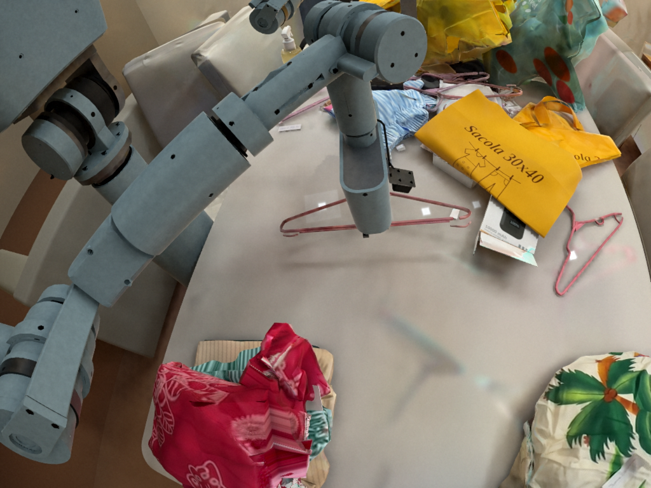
Question: From the camera, how far is the yellow shopping bag seen at (528, 157) (m)?
Answer: 0.484

Question: Range to pixel (306, 279) (m)?
Answer: 0.516

Question: the white power bank box seen at (496, 235) or the red floral folded cloth seen at (191, 411) nearer to camera
Answer: red floral folded cloth

Question: What's the 3D distance pixel (637, 131) to the yellow shopping bag seen at (528, 157) (m)?
Answer: 1.664

Question: Please determine how far apart the white power bank box seen at (496, 235) and the red floral folded cloth seen at (191, 411) are. (Unit: m)
Answer: 0.487

Question: Nearer to camera: pixel (637, 131), or pixel (495, 43)?
Answer: pixel (495, 43)

Question: quick q: the dusty pink hanger seen at (306, 231) under 0.37 metres from the cam? Reply YES or NO.
Answer: NO

